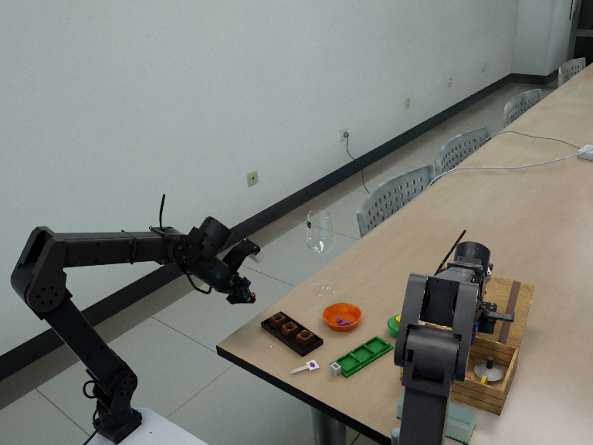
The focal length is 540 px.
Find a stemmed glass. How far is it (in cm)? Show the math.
Pixel: (320, 229)
Endpoints: (319, 209), (322, 296)
Size in the image = sqrt((322 - 319)^2 + (296 - 209)^2) = 87 px
Actual size ≈ 23.4 cm
Depth = focal length * actual size / size in the image = 540 * 23.4 / 87 = 145.2 cm
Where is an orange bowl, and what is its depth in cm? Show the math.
Pixel: (350, 311)
Endpoints: (322, 317), (361, 317)
Size in the image = 361 - 322 = 39 px
Actual size ≈ 9.3 cm
Depth = focal length * actual size / size in the image = 540 * 9.3 / 39 = 128.8 cm
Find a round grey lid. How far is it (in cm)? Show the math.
Pixel: (488, 368)
Endpoints: (481, 361), (496, 380)
Size in the image = sqrt((496 - 481)^2 + (380 - 361)^2) = 24 px
Actual size ≈ 5.3 cm
Depth = focal length * actual size / size in the image = 540 * 5.3 / 24 = 119.2 cm
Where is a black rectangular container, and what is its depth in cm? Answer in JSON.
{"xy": [296, 347], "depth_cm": 121.6}
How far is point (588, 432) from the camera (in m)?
0.971
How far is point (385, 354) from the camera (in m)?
1.193
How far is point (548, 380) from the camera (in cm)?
109.0
